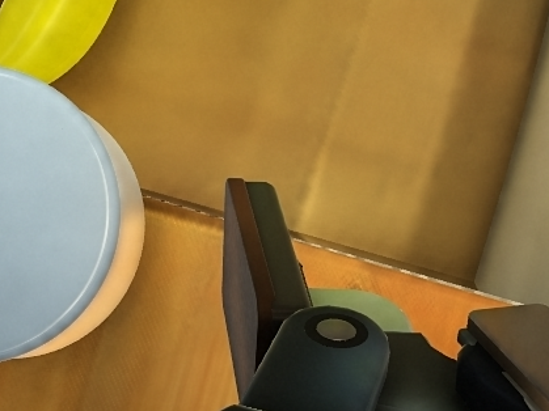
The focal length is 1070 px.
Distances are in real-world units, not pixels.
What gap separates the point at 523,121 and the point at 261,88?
6.9cm

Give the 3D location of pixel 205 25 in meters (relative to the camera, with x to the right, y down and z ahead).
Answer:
(-0.019, -0.050, 0.294)

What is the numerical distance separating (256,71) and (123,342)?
0.116 meters

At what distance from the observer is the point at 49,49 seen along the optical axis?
27.1cm

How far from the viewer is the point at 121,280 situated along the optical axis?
17.3 cm

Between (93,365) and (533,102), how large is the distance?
147mm

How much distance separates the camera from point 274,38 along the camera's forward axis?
0.963 feet

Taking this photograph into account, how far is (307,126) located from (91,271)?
0.166m

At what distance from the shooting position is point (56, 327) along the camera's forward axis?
131 mm

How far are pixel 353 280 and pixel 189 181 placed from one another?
3.82 inches

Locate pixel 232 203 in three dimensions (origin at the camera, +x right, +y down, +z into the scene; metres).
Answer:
(-0.006, 0.000, 0.150)

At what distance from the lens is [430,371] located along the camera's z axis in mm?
121

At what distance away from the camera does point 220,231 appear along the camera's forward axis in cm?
20.1

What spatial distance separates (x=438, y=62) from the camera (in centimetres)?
29.2

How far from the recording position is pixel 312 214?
0.959 ft

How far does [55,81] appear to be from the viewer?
0.294 metres

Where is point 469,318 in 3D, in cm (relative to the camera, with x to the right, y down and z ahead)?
(2.0, 1.2, 11.8)
